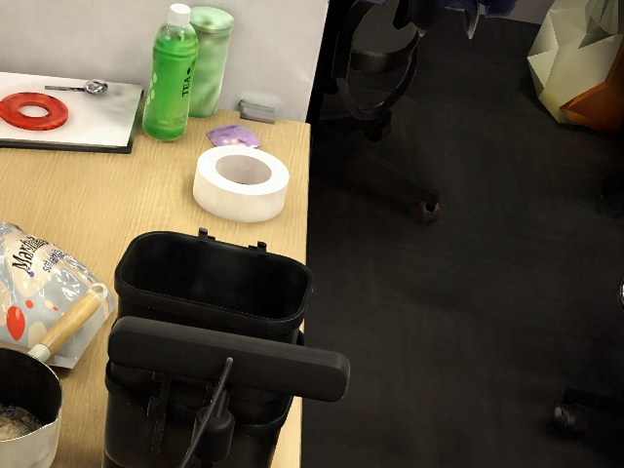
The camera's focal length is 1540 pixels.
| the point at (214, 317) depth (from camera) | 1.50 m. |
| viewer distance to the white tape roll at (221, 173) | 2.24 m. |
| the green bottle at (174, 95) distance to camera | 2.28 m. |
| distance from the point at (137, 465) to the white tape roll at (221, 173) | 0.71 m. |
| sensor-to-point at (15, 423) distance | 1.73 m. |
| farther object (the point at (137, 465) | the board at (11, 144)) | The board at (11, 144). |
